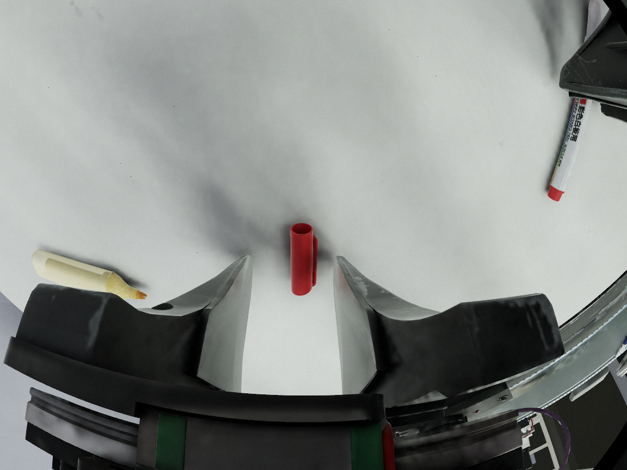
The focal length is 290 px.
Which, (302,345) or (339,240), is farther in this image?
(302,345)

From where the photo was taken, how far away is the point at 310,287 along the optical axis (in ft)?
0.51

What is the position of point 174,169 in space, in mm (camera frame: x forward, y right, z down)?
(123, -66, -31)

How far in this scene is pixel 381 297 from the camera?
0.09 metres

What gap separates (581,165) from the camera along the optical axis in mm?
123

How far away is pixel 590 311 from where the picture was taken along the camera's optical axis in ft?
0.74

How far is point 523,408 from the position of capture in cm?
29.7

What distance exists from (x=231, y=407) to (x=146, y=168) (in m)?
0.13

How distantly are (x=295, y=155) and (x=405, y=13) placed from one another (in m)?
0.08

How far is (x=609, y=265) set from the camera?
0.601ft

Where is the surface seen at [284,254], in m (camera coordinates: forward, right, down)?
(0.155, -0.016, 0.011)

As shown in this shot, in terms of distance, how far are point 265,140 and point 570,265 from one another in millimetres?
258

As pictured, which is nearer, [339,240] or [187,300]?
[187,300]

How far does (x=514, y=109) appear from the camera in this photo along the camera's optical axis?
0.11m

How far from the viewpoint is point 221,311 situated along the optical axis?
8.7 cm

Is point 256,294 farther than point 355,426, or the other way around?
point 256,294

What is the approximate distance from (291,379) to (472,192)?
0.22m
